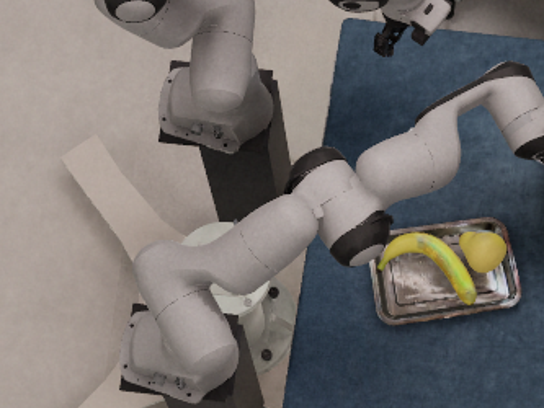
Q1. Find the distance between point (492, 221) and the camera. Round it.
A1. 4.3 m

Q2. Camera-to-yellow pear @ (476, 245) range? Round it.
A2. 4.2 m

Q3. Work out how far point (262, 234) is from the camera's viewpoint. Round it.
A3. 3.8 m

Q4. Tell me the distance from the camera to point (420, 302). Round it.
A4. 4.3 m

